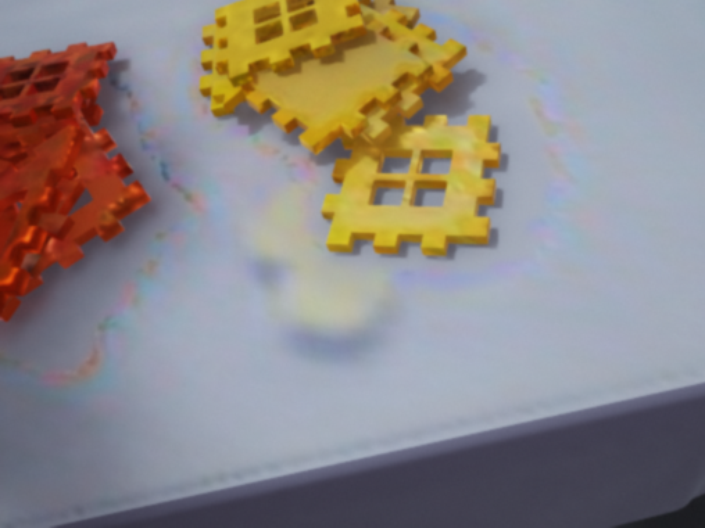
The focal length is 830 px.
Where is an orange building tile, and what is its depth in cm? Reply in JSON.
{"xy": [106, 182], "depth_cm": 26.5}
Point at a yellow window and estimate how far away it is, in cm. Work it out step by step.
Location: (462, 214)
Endpoints: (343, 185), (496, 185)
Apparent size = 496 - 343 = 153 px
True size ≈ 4.7 cm
Distance = focal length · true size / apparent size = 830 · 4.7 / 153 = 25.5 cm
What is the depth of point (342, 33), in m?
0.27
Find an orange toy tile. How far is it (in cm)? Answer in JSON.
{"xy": [35, 186], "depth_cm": 25.8}
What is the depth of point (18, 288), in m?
0.24
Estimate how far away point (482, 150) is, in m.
0.25
